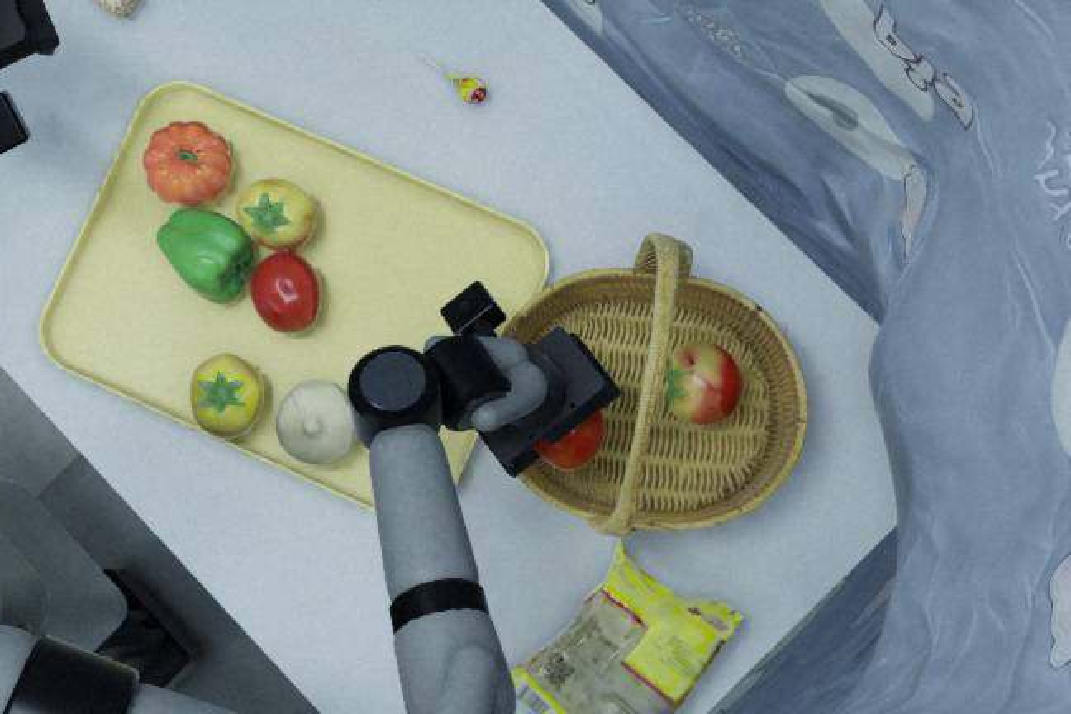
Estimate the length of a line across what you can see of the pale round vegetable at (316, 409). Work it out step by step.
True size ≈ 7.6 cm
Edges: (316, 380), (316, 464)
Size in pixels = 464 - 380 = 84 px
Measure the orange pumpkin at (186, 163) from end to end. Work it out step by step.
True size ≈ 8.4 cm
Edges: (142, 163), (233, 163)
Size in pixels = 233 - 142 = 91 px
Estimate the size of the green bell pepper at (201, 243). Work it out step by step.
True size ≈ 9.3 cm
Edges: (172, 214), (243, 285)
Size in pixels = √((243 - 172)² + (285 - 214)²) = 100 px
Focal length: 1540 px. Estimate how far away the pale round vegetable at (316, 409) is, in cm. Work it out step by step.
Distance from the camera = focal length × true size / size in pixels = 1540 × 7.6 / 84 = 139.3 cm
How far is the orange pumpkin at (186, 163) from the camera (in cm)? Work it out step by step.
Distance from the camera = focal length × true size / size in pixels = 1540 × 8.4 / 91 = 142.2 cm
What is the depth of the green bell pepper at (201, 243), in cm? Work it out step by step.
Distance from the camera = focal length × true size / size in pixels = 1540 × 9.3 / 100 = 143.2 cm
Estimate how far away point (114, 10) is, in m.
1.465
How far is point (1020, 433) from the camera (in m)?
0.902
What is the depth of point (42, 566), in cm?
119.8
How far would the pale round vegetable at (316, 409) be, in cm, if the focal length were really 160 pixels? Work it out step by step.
Distance from the camera = focal length × true size / size in pixels = 160 × 7.6 / 84 = 14.5 cm
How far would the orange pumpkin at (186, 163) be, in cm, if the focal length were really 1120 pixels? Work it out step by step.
Distance from the camera = focal length × true size / size in pixels = 1120 × 8.4 / 91 = 103.4 cm
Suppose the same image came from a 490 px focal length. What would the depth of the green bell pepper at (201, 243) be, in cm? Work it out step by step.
Distance from the camera = focal length × true size / size in pixels = 490 × 9.3 / 100 = 45.6 cm
